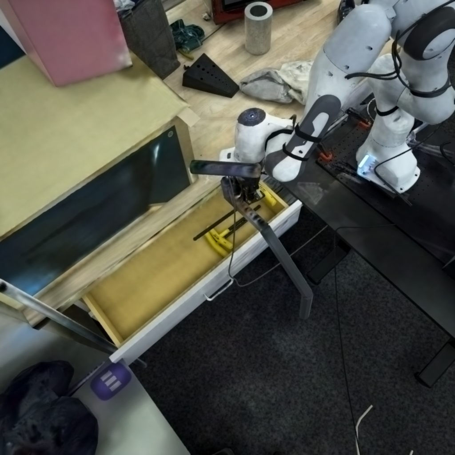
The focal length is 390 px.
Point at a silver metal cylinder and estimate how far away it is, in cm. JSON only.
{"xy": [256, 19], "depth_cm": 139.2}
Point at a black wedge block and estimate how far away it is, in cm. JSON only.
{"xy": [210, 72], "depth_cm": 145.5}
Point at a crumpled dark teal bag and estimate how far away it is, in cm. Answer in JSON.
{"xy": [193, 43], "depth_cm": 154.3}
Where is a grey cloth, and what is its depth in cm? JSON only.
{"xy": [262, 88], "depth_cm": 140.9}
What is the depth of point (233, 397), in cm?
181.5
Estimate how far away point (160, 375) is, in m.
1.878
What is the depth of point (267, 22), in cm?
140.8
